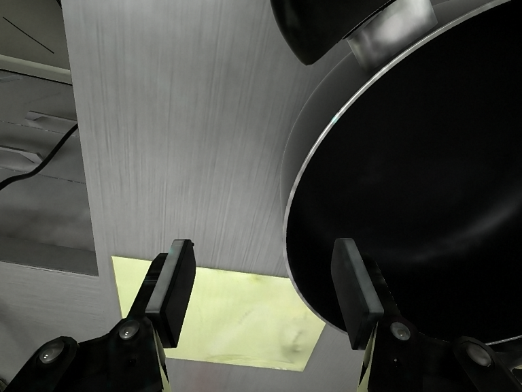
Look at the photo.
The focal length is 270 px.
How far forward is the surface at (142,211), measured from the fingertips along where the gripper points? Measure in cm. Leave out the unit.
14
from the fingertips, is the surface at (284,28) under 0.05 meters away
no
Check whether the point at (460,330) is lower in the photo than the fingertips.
yes
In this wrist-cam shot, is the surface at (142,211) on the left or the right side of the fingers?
left
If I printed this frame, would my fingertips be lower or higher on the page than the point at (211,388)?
higher
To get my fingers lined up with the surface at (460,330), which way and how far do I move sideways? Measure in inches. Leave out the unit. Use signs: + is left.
-7
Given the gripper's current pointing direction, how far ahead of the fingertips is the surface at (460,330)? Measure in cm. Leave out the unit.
4
